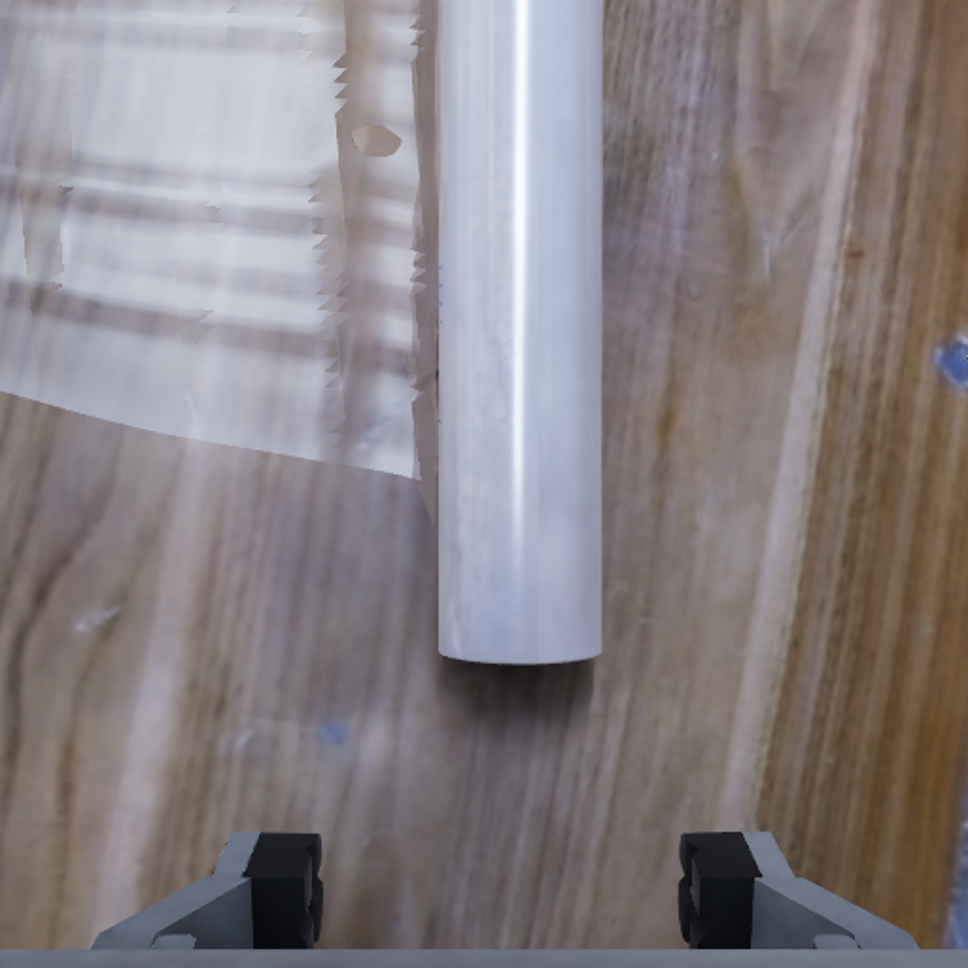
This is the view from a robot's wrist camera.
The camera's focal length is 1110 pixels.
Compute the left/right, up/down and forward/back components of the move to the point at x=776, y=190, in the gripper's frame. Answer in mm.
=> Right: 86 mm; up: 125 mm; forward: 177 mm.
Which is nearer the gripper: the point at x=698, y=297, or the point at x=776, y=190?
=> The point at x=698, y=297.
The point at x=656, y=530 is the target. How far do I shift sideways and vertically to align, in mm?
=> Right: 49 mm; up: 24 mm.
